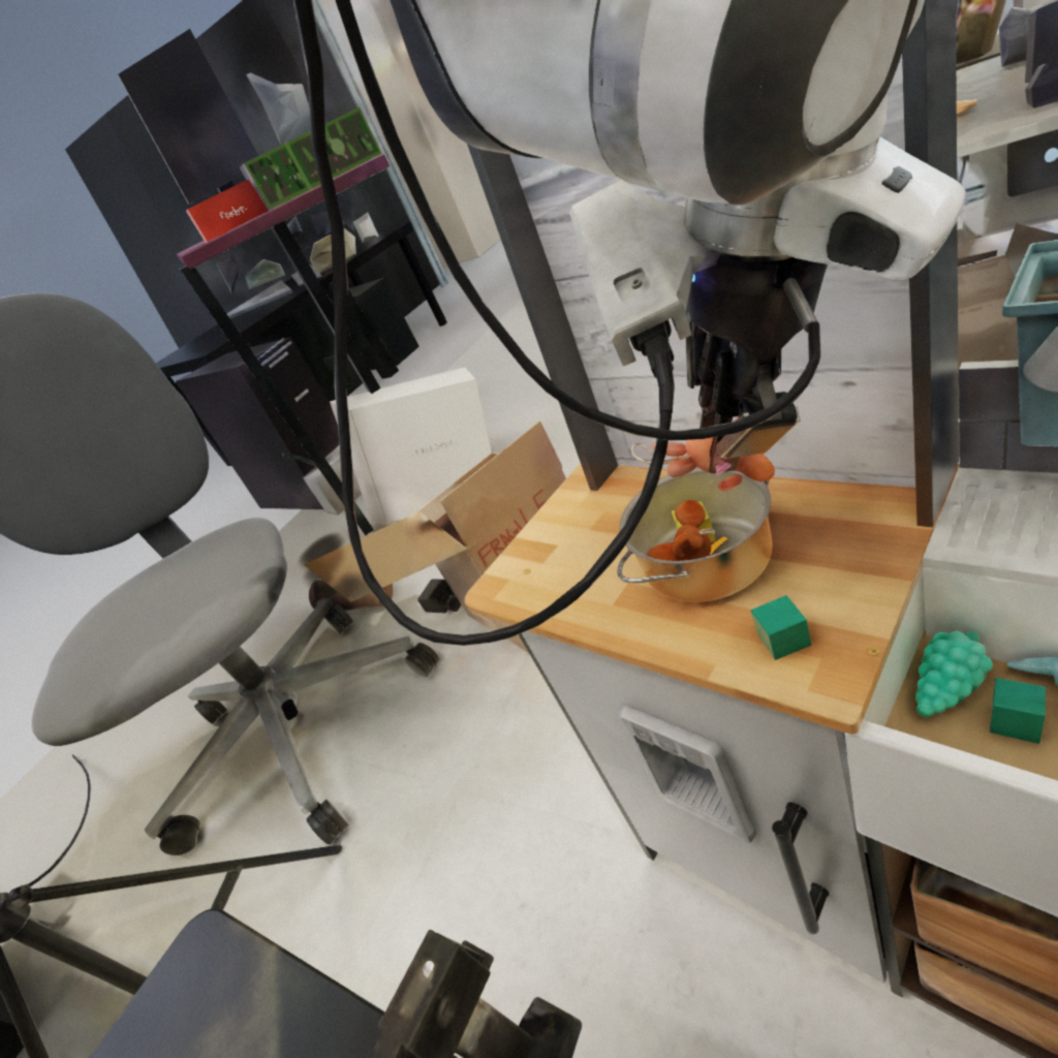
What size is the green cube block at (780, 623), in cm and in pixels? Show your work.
Real size ≈ 4.0 cm
Edges: (771, 601), (792, 652)
Size in pixels = sqrt((792 - 771)^2 + (652 - 601)^2) = 55 px
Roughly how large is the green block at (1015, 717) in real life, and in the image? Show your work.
Real size ≈ 4.0 cm
Edges: (1012, 737), (1022, 683)
Size in pixels = sqrt((1022 - 1012)^2 + (737 - 683)^2) = 55 px
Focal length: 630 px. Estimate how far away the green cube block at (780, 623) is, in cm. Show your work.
Distance from the camera = focal length * real size / size in pixels = 630 * 4.0 / 55 = 45.8 cm
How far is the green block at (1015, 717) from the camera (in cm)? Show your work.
Distance from the camera = focal length * real size / size in pixels = 630 * 4.0 / 55 = 45.8 cm
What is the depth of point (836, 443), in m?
0.569
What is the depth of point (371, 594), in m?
1.697
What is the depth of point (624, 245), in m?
0.334
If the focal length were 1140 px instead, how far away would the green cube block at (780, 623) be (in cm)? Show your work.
Distance from the camera = focal length * real size / size in pixels = 1140 * 4.0 / 55 = 82.9 cm
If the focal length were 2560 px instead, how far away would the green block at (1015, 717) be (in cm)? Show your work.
Distance from the camera = focal length * real size / size in pixels = 2560 * 4.0 / 55 = 186.2 cm
